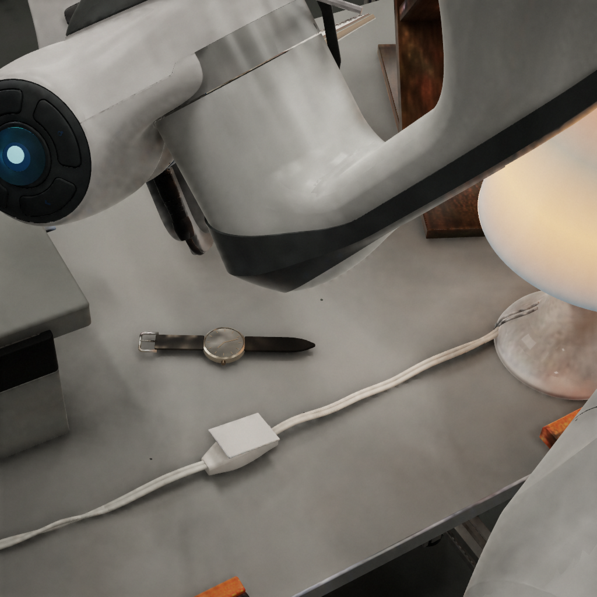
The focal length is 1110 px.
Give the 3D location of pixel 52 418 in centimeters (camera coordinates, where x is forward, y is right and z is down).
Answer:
(81.0, -18.0, 8.8)

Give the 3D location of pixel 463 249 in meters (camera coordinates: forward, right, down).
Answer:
(0.990, 0.148, -0.044)

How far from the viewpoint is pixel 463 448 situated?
838mm

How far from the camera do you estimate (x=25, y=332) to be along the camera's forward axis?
2.452ft

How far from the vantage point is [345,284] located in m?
0.954

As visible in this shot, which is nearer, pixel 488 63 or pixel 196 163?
pixel 488 63

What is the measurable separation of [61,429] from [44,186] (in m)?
0.350

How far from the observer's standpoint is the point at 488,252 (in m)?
0.990

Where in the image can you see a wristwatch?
(227, 349)

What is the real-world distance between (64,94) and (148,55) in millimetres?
43

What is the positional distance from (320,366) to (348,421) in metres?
0.059

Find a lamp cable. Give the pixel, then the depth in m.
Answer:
[287,424], 0.831 m

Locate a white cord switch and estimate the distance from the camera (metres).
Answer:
(238,441), 0.802 metres

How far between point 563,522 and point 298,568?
34.3cm

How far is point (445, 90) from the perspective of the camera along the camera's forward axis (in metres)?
0.429

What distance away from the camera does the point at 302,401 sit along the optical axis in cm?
86.2

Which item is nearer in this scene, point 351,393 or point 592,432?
point 592,432

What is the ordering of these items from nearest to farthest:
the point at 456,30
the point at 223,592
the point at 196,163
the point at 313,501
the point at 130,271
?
1. the point at 456,30
2. the point at 196,163
3. the point at 223,592
4. the point at 313,501
5. the point at 130,271

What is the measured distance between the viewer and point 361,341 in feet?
2.982

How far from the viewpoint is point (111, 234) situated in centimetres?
98.4
